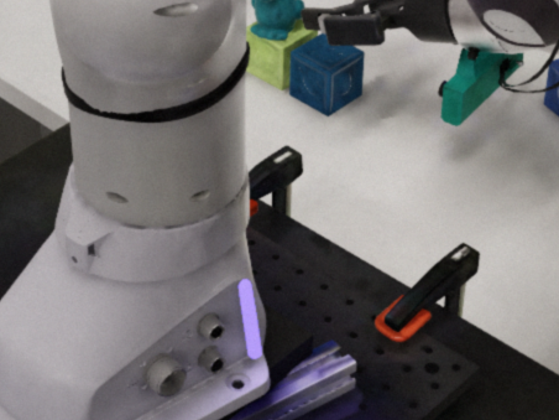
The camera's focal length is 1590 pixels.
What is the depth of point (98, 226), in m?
0.99
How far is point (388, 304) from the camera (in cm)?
122.5
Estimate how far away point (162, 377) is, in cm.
100.3
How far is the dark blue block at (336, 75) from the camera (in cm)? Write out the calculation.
Real span ≈ 7.6 cm
Endpoints: (289, 72), (363, 77)
Span in the image = sqrt((363 - 289)^2 + (77 - 72)^2) = 74 px
Distance = focal length * real span / span in the image = 1590 * 7.6 / 74 = 163.3 cm
